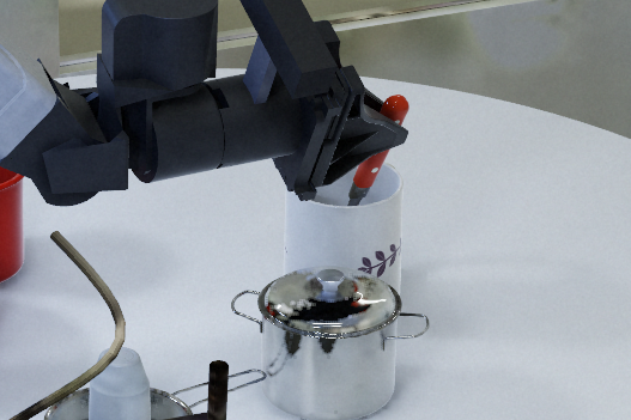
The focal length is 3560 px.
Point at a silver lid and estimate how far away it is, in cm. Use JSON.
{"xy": [283, 302], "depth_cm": 234.8}
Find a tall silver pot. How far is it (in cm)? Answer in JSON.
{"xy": [297, 369], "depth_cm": 234.7}
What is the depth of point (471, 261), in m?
2.560
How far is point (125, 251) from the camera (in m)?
2.569
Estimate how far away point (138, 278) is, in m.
2.535
